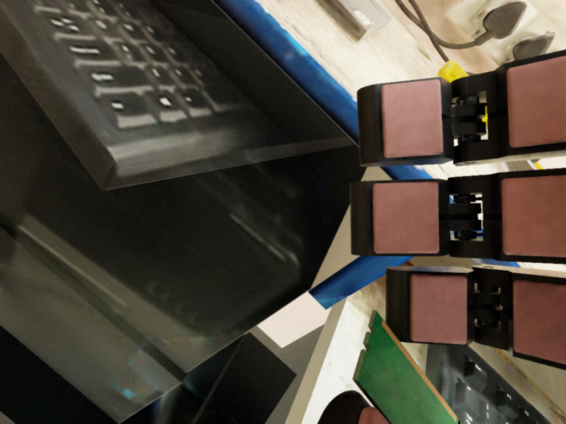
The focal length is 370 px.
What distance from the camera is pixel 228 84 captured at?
28.7 centimetres

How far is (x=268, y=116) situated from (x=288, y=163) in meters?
0.044

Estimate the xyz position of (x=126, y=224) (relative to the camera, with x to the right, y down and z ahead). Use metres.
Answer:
(-0.119, 0.010, 0.279)

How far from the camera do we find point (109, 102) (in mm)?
198

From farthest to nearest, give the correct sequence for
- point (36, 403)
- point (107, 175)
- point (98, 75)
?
point (36, 403)
point (98, 75)
point (107, 175)

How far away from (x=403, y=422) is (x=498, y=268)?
6.5 centimetres

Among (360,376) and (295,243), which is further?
(295,243)

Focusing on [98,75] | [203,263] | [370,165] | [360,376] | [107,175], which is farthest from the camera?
[203,263]

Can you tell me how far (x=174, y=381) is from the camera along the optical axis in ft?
1.150

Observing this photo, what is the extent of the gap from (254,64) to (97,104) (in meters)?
0.179

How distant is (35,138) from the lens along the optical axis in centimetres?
26.9

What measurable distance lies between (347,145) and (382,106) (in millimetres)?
302

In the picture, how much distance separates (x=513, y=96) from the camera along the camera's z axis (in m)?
0.108

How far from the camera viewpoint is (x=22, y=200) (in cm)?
31.3

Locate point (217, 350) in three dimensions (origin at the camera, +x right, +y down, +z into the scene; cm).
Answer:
(-5.7, 12.0, 31.6)

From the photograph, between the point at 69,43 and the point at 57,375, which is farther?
the point at 57,375

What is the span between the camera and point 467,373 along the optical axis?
262 mm

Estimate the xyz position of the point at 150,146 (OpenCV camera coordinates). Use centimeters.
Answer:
(-7.2, -3.6, 19.8)

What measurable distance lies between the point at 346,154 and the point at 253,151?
16.6 centimetres

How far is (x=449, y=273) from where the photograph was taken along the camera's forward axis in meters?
0.130

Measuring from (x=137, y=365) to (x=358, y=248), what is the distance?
322mm

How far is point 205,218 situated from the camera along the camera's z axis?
0.246 meters
